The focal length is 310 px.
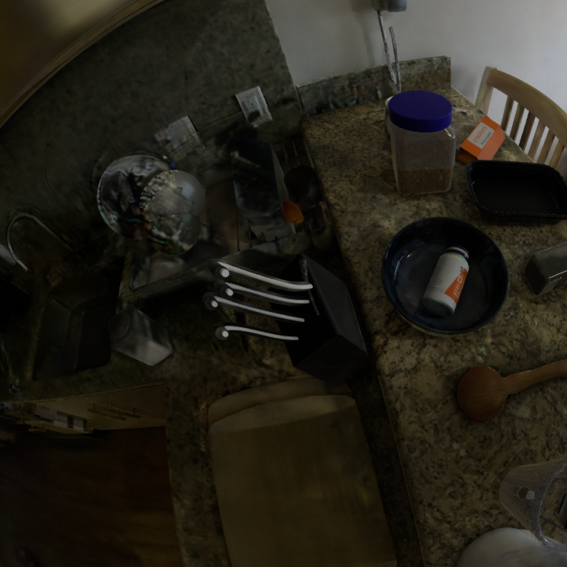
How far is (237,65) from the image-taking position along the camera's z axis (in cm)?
64.2

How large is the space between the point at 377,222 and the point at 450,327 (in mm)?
237

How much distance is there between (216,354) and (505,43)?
1.210m

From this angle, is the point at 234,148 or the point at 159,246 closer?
the point at 159,246

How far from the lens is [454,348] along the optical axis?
0.392 metres

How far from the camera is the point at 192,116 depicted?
748mm

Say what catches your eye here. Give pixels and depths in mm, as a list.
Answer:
- cabinet door (97,415): 1126 mm
- knife block (329,347): 392 mm
- clear jar (423,151): 451 mm

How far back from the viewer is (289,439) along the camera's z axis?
484 millimetres

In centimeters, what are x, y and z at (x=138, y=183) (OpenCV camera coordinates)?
(-38.9, -26.2, 73.4)

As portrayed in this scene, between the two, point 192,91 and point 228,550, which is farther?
point 192,91

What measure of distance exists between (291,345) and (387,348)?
0.456 ft

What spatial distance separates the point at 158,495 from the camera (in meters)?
1.326

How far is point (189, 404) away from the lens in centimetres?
61.1

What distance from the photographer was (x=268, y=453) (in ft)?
1.581

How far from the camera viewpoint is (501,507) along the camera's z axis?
259mm

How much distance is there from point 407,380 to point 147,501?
5.598 ft

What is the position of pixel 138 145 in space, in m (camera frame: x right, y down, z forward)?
(-0.415, -0.382, 0.751)

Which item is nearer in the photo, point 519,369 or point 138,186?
point 519,369
